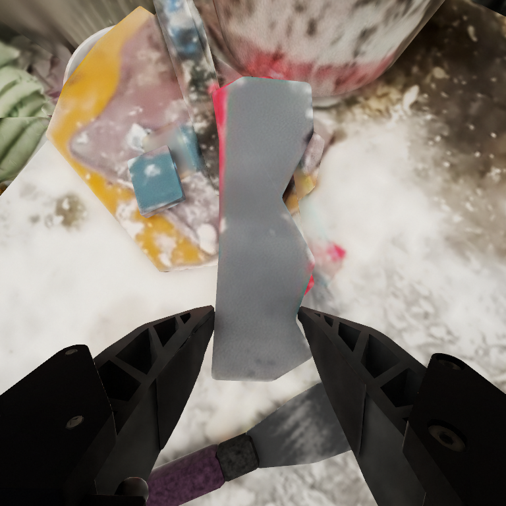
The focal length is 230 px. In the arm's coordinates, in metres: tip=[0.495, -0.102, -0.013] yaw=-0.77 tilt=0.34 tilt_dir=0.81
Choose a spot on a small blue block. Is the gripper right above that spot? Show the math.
Small blue block: at (153, 172)
Going straight down, the gripper lands at: (257, 307)
Gap right in the picture ≈ -0.071 m
Gap up in the picture ≈ 0.089 m
Picture right, in the arm's axes = (cos(yaw), sin(yaw)) = (cos(-0.77), sin(-0.77)) = (0.718, -0.696)
Picture up, in the arm's axes = (-sin(yaw), cos(yaw)) = (0.696, 0.718)
Move = gap right × picture right + gap up × picture up = -0.071 × (0.718, -0.696) + 0.089 × (0.696, 0.718) = (0.011, 0.113) m
New position = tip + move = (0.495, -0.102) + (0.011, 0.113) = (0.506, 0.011) m
Length of the move = √(0.011² + 0.113²) = 0.114 m
Lined up (within 0.02 m)? 0.114 ≥ 0.02, so no
